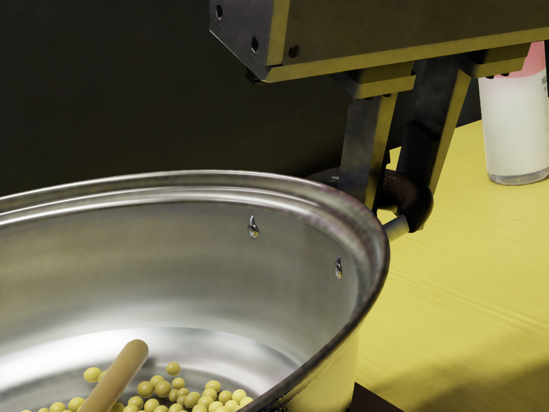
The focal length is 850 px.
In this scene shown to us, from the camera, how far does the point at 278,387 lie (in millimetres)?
205

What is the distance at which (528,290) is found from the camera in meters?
0.561

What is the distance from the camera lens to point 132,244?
426mm

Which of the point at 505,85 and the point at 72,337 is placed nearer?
the point at 72,337

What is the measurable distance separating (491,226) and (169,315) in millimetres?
348

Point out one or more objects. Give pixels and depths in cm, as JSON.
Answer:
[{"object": "wooden utensil", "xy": [129, 353], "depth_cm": 39.1}]

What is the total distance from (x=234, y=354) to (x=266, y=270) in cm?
4.3

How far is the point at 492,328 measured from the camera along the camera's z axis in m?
0.520

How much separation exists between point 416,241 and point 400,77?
38.3 cm

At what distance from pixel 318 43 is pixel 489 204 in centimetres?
48.7

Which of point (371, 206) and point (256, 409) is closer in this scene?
point (256, 409)

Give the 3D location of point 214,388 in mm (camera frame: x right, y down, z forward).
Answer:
(-27, 81, 376)

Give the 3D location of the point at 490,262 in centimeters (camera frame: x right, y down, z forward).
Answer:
(15.7, 4.1, 61.5)

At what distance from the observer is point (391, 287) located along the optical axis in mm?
603

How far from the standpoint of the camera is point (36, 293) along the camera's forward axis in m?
0.429

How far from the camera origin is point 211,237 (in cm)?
40.8

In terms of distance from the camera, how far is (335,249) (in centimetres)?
33.3

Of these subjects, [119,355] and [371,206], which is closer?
[371,206]
